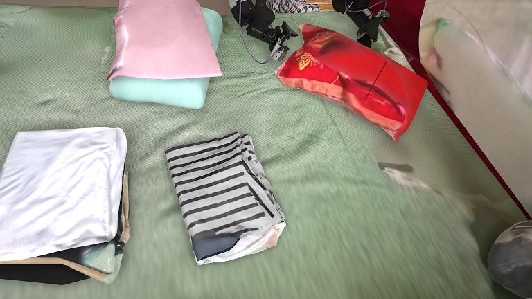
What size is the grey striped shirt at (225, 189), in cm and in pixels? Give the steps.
Real size ≈ 25.8 cm
Edges: (180, 205), (265, 176)
Apparent size = √((265 − 180)² + (205 − 176)²) = 90 px
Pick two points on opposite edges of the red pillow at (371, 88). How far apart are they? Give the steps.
Real size ≈ 52.7 cm
Edges: (297, 50), (416, 111)
Apparent size = √((416 − 297)² + (111 − 50)²) = 134 px
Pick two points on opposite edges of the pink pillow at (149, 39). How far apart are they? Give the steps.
Real size ≈ 30.0 cm
Edges: (115, 40), (210, 38)
Apparent size = √((210 − 115)² + (40 − 38)²) = 95 px
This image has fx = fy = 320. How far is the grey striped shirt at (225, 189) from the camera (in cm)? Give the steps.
Depth = focal length × real size / apparent size = 320 × 25.8 / 90 = 91.7 cm
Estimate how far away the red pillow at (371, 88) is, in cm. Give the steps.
Depth = focal length × real size / apparent size = 320 × 52.7 / 134 = 125.9 cm
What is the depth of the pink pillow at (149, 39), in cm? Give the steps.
Depth = focal length × real size / apparent size = 320 × 30.0 / 95 = 101.1 cm
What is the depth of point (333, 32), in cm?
136.9
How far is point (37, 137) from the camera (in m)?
0.82
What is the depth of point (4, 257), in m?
0.61
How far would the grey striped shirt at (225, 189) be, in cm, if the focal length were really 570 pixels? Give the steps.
Depth = focal length × real size / apparent size = 570 × 25.8 / 90 = 163.4 cm
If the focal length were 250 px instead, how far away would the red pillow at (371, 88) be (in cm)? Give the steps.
Depth = focal length × real size / apparent size = 250 × 52.7 / 134 = 98.3 cm
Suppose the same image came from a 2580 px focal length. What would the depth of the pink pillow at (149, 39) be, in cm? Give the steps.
Depth = focal length × real size / apparent size = 2580 × 30.0 / 95 = 814.7 cm
